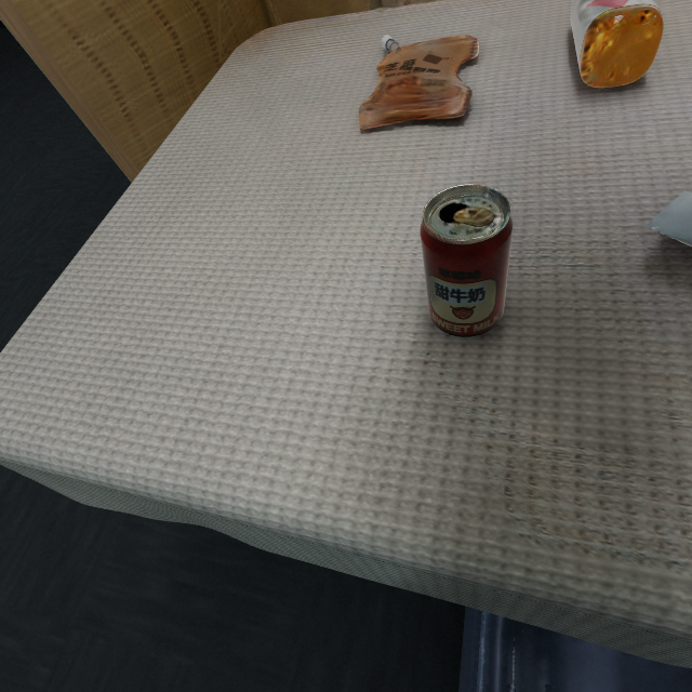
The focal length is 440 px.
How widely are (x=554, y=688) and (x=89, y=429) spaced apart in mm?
564

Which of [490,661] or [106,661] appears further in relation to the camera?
[106,661]

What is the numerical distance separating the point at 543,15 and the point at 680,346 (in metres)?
0.491

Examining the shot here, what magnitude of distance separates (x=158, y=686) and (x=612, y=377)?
102.3 centimetres

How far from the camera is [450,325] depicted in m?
0.300

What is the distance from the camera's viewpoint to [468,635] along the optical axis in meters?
0.547

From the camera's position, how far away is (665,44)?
451 millimetres

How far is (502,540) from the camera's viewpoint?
0.759 ft

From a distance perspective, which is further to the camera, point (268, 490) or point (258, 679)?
point (258, 679)

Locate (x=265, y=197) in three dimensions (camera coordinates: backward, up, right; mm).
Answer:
(-455, 153, -83)

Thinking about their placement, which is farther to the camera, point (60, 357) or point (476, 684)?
point (476, 684)

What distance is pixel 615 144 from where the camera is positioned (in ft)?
1.257

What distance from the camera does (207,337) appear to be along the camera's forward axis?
14.20 inches

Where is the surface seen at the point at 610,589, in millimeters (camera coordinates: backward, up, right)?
(-212, -117, 127)

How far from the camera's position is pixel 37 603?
1008 mm

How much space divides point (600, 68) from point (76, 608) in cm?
131.7

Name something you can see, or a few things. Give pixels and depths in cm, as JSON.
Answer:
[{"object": "red drink can", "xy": [465, 273], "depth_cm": 25.4}, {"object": "brown spout pouch", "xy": [438, 92], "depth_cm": 47.4}]

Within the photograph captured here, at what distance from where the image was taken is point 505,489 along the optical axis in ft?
0.804
